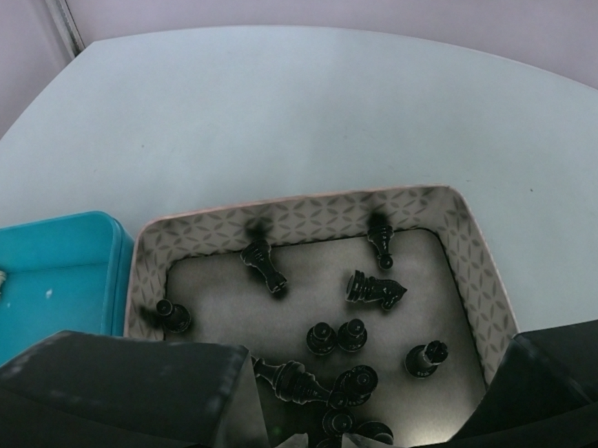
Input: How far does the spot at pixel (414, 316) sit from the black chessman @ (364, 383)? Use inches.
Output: Around 2.7 in.
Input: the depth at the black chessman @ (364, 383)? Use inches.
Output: Around 4.7 in.
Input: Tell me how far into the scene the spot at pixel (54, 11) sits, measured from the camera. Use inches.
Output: Around 13.7 in.
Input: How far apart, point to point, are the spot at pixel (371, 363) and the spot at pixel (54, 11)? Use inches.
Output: Around 23.8 in.
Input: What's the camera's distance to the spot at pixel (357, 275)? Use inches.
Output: Around 6.7 in.
